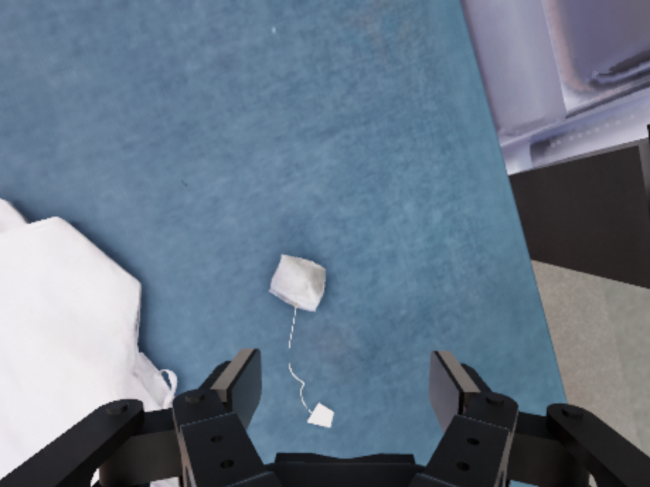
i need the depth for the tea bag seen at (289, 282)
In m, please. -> 0.32 m or so.
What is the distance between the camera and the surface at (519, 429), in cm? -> About 9 cm.
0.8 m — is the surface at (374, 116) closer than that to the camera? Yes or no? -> yes
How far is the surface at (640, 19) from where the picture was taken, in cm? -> Close to 35 cm.
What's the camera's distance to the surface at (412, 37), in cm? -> 33 cm, roughly.
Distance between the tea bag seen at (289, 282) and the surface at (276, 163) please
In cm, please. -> approx 11 cm
